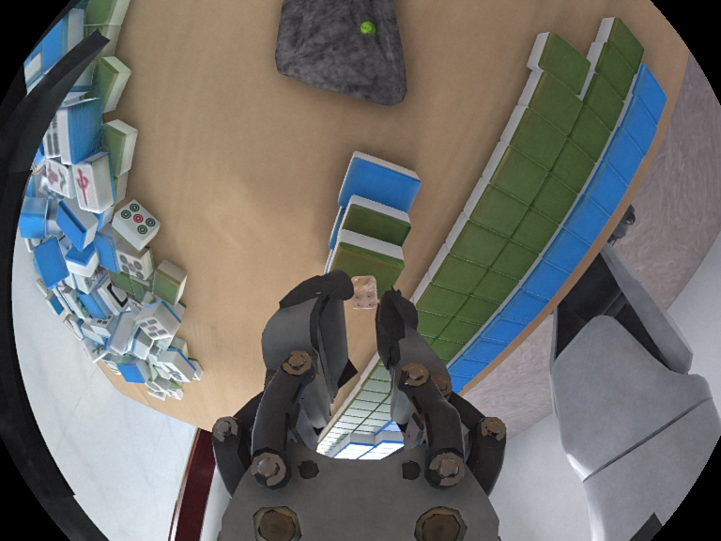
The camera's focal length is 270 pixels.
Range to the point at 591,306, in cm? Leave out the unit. 50.6
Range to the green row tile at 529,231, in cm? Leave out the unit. 17.0
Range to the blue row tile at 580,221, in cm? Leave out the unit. 15.9
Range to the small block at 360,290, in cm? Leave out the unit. 12.0
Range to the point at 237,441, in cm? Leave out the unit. 6.6
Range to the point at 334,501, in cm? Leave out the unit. 4.9
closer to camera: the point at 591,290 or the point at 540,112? point at 540,112
